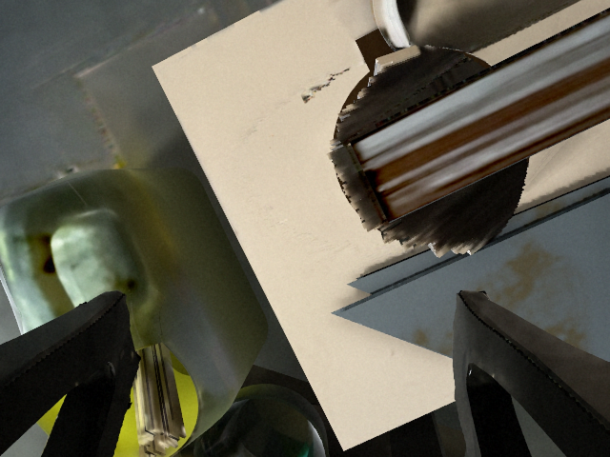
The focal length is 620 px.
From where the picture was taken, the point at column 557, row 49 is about 24.4 centimetres away.
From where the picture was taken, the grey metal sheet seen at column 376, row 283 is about 34.7 centimetres away.
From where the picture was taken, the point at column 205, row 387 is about 57.1 centimetres away.
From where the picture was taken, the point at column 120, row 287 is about 52.8 centimetres away.
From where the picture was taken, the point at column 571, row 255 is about 33.1 centimetres away.
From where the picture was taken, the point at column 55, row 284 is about 53.3 centimetres away.
